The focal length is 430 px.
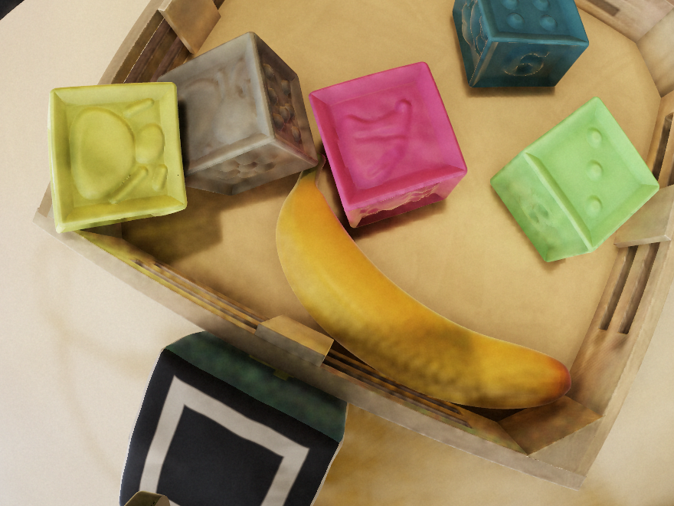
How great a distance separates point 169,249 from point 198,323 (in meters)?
0.071

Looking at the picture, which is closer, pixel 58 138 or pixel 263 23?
pixel 58 138

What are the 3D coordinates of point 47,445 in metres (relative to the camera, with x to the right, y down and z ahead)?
(-0.204, 0.130, 0.232)

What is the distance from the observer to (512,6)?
0.172 metres

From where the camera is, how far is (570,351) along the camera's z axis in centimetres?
20.8

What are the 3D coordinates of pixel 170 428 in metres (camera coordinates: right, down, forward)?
(-0.063, 0.064, 0.143)

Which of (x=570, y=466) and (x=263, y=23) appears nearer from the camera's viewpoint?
(x=570, y=466)

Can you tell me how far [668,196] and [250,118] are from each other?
20.1 centimetres

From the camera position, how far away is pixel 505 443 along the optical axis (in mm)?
167

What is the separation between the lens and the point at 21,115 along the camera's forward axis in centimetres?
25.0

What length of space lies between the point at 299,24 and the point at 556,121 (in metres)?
0.161

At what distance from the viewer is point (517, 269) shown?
0.700ft

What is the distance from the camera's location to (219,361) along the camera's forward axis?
6.18 inches

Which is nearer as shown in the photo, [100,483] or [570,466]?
[570,466]

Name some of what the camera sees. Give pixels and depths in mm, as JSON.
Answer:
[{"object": "blue block", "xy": [500, 12], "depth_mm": 173}, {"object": "gray block", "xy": [225, 90], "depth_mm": 170}, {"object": "green block", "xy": [595, 193], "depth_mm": 164}, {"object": "yellow banana", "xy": [305, 241], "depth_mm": 188}, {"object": "yellow-green block", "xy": [109, 172], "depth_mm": 146}, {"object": "pink block", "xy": [389, 152], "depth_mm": 169}]

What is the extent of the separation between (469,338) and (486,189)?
3.22 inches

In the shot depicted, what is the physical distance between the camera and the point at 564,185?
0.544 feet

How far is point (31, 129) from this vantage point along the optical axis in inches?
9.75
